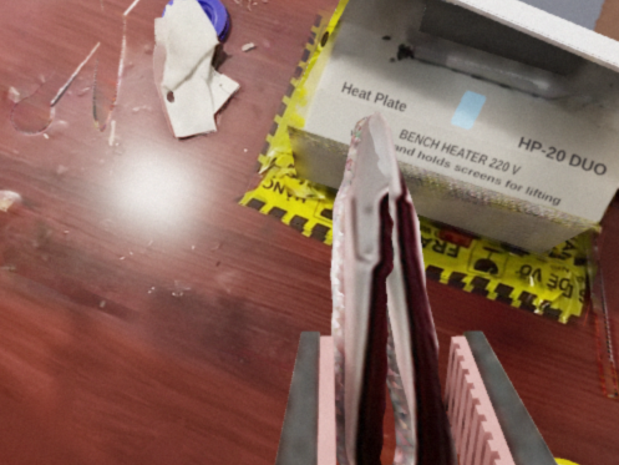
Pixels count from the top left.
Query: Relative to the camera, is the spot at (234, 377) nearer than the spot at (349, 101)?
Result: no
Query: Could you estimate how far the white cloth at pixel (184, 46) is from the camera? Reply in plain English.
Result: That's 374 mm.
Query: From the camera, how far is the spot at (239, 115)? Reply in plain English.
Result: The camera is 392 mm from the spot at (239, 115).
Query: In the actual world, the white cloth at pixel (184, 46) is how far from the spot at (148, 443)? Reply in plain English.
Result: The distance is about 269 mm.
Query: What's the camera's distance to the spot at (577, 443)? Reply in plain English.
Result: 331 mm from the camera.
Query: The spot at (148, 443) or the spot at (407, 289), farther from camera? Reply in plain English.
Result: The spot at (148, 443) is further.
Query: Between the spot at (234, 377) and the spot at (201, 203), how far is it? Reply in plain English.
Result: Just about 122 mm.
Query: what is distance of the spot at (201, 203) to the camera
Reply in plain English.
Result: Approximately 376 mm.
